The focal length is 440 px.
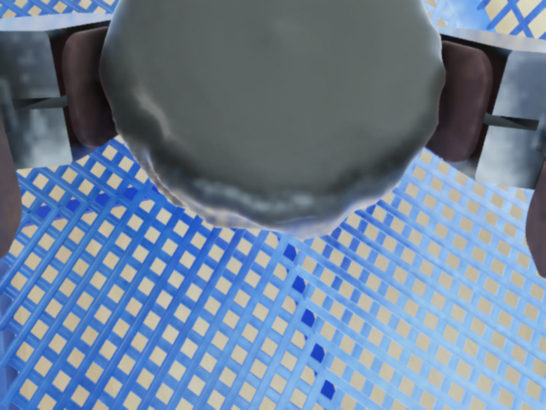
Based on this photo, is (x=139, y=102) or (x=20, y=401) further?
(x=20, y=401)

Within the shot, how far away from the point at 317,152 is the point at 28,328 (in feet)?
0.39

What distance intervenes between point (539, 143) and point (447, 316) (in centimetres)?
7.4

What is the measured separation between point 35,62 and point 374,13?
0.269 feet

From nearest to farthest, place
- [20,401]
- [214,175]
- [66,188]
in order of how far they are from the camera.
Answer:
[214,175] → [20,401] → [66,188]

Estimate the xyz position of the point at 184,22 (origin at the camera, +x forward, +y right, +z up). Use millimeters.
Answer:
(106, -22, 44)

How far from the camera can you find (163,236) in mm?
160

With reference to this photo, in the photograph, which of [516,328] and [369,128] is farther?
[516,328]

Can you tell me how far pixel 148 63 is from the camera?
0.10 metres

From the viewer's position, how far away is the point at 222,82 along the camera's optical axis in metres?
0.10

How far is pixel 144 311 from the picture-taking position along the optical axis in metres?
0.15

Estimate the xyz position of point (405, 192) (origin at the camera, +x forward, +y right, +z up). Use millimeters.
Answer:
(170, 52, 5)

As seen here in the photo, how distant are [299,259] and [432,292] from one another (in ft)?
0.16

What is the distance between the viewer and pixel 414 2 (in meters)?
0.11

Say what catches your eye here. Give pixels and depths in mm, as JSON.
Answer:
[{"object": "blue basket", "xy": [287, 255], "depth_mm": 163}]

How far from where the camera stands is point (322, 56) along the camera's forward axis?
0.11 m

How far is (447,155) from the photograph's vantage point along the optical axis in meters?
0.12

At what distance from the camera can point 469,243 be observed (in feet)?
0.54
